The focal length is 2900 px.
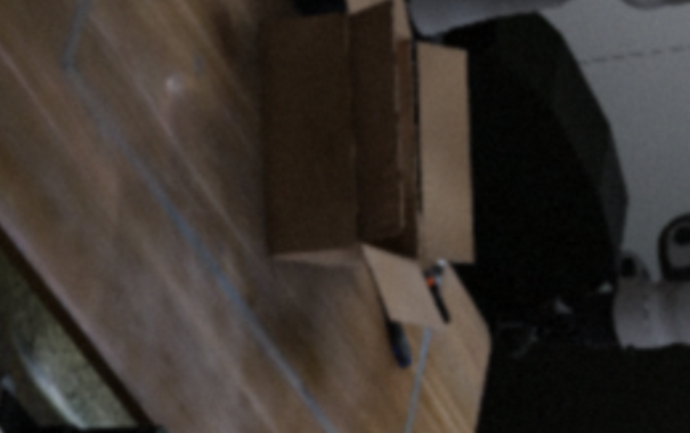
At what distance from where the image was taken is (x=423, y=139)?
156.81 inches

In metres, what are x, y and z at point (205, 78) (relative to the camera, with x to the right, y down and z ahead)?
(-0.178, -0.176, 3.703)

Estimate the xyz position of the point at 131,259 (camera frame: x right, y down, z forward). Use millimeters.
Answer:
(-256, 51, 3473)

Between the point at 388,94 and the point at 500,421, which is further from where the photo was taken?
the point at 500,421

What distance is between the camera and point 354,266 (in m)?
4.078

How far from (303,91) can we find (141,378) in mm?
535

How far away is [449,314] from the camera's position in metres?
4.389

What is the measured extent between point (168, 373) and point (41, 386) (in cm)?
148.1

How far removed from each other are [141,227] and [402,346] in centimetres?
74.5

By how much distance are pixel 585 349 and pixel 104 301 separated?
262.7cm

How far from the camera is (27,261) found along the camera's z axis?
3.251 m

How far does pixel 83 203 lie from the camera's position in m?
3.378

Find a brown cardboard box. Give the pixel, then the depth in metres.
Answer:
[338,205], 3.781 metres

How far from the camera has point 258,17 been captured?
386.6 centimetres

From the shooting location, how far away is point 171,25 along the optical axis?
3.627 m

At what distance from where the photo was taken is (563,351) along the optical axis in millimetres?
5926

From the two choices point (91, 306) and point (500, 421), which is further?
point (500, 421)
